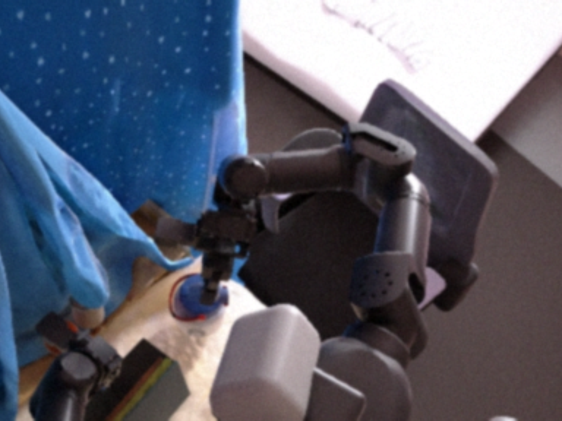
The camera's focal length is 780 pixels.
Prompt: Estimate the distance between the camera and the green book seen at (148, 383). (Unit: meters)
Response: The camera is 1.50 m from the green book seen at (148, 383).

Prompt: For this image, determine the depth of the spot at (400, 374). (Unit: meters)
Response: 1.06 m, roughly.

Prompt: Quick one: depth of the spot at (409, 246) in meters?
Response: Somewhere near 1.22 m.

Prompt: Looking at this photo, what's the depth of the spot at (534, 260) in meters?
Response: Somewhere near 2.81 m.

Prompt: Need depth of the spot at (495, 303) from the camera. (Unit: meters)
Response: It's about 2.69 m away.

Prompt: which one closer to camera, the spot at (309, 225) or the spot at (78, 418)?
Response: Closer: the spot at (78, 418)

Prompt: distance from camera to the spot at (85, 334) in meters?
Response: The camera is 1.37 m from the spot at (85, 334).

